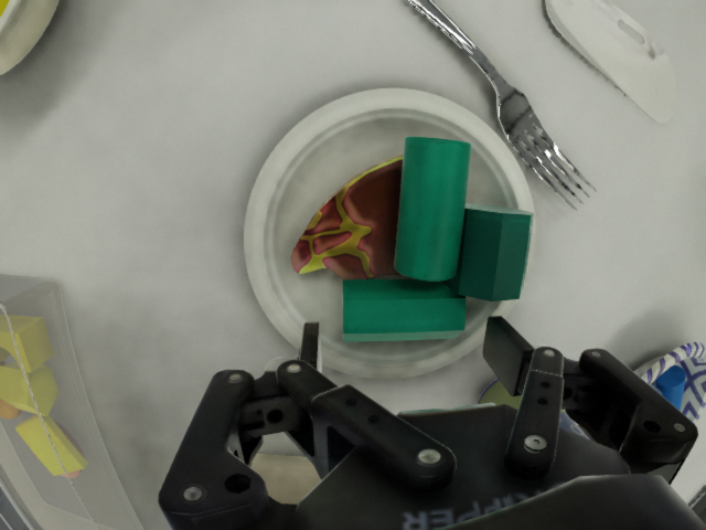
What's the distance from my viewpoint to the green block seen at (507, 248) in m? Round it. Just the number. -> 0.15
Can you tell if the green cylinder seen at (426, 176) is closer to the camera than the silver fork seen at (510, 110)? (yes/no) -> Yes.
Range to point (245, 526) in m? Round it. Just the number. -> 0.06
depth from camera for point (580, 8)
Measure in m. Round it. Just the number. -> 0.16
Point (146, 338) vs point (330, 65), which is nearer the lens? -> point (330, 65)
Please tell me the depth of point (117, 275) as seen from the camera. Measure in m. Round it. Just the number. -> 0.19
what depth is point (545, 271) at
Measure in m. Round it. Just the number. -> 0.20
